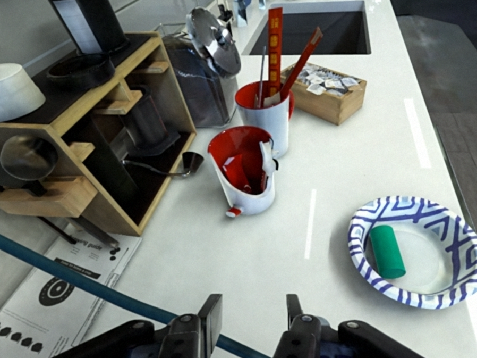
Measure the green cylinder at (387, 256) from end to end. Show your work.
Actual size: about 6.7 cm
Opposite edges: (378, 225), (394, 278)
Size in pixels = sqrt((394 - 378)^2 + (278 - 225)^2) = 55 px
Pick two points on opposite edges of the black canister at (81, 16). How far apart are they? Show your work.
Actual size: about 6.7 cm
Opposite edges: (63, 26), (110, 3)
Size in pixels = sqrt((110 - 63)^2 + (26 - 3)^2) = 52 px
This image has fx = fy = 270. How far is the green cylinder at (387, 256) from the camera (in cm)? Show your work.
Distance from the camera = focal length * actual size / size in pixels = 270 * 6.7 / 55 = 32.9 cm
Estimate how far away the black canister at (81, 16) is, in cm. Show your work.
Distance from the camera = focal length * actual size / size in pixels = 270 * 6.7 / 52 = 34.8 cm
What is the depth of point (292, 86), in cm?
56.8
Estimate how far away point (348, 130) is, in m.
0.535
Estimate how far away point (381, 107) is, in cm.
57.8
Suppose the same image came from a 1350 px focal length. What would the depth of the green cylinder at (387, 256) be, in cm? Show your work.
Distance from the camera = focal length * actual size / size in pixels = 1350 * 6.7 / 55 = 164.5 cm
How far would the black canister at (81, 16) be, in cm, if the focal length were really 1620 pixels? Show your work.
Distance from the camera = focal length * actual size / size in pixels = 1620 * 6.7 / 52 = 208.7 cm
